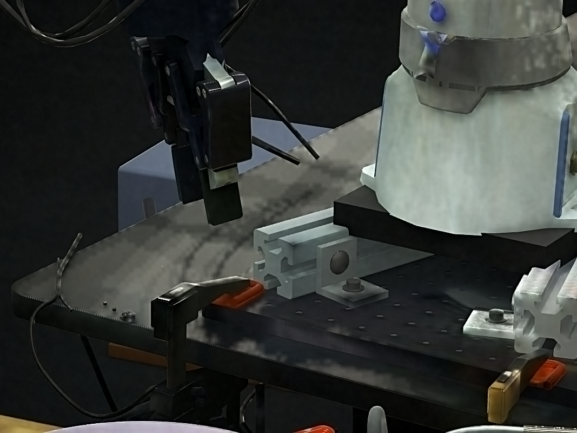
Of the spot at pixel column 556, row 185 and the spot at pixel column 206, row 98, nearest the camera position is the spot at pixel column 206, row 98.
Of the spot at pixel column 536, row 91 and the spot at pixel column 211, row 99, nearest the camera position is the spot at pixel column 211, row 99.
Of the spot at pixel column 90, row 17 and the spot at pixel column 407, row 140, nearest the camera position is the spot at pixel column 90, row 17.
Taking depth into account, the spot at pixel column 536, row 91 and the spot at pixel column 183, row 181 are 30 cm apart.
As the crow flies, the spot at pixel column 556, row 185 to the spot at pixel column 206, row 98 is 37 cm.
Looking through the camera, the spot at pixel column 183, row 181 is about 158 cm away.
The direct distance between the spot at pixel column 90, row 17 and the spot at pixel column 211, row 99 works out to 9 cm.
